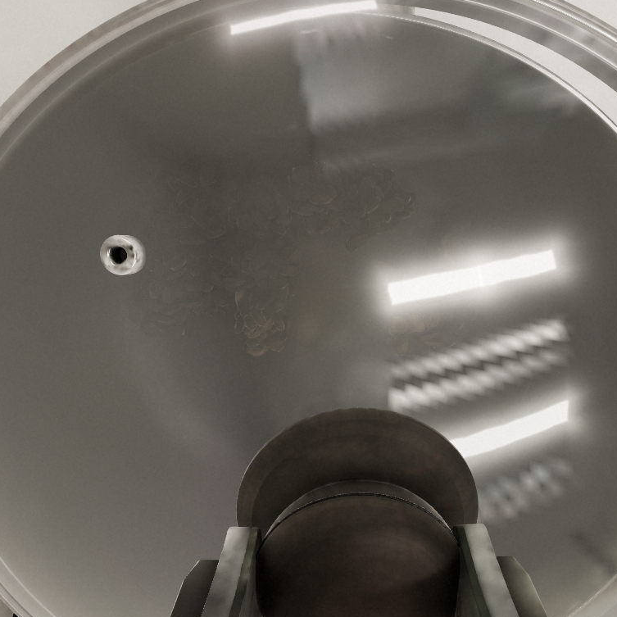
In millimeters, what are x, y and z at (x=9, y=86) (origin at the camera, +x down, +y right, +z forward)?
(-100, -135, 233)

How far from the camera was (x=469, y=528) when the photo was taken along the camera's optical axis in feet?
0.329

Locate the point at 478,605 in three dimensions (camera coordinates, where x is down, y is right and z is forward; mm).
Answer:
(53, 30, 83)

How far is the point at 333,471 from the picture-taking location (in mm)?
106

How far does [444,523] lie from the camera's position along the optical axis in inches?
3.82

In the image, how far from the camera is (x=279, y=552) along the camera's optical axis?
9.4cm

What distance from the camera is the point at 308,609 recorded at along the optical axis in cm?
9.3

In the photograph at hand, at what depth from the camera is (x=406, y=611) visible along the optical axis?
92mm

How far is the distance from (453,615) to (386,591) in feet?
0.064

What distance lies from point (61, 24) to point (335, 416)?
21.9 centimetres

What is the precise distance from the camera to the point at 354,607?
0.300ft

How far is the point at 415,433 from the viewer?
4.28 inches

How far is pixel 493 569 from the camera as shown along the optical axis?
90 millimetres

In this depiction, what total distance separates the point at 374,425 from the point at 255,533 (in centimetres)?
3.4

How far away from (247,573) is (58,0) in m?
0.244

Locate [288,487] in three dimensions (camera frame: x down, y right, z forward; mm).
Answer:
(41, -4, 109)

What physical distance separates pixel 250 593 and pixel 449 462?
0.167 feet
